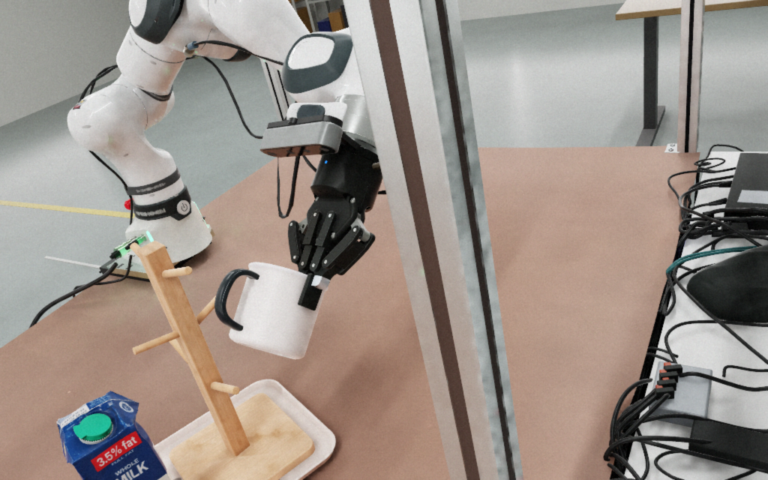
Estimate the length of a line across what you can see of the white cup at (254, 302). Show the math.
Actual size ≈ 11.3 cm
Endpoints: (217, 290), (314, 323)
Apparent size = √((314 − 217)² + (323 − 290)²) = 102 px
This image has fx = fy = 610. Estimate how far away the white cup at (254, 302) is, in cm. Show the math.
Distance = focal length × actual size / apparent size = 610 × 11.3 / 102 = 67.6 cm
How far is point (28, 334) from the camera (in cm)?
128.9
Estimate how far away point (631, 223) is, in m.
1.18
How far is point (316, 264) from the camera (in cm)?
66.3
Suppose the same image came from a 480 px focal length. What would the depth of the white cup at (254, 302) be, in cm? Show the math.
Distance = focal length × actual size / apparent size = 480 × 11.3 / 102 = 53.2 cm
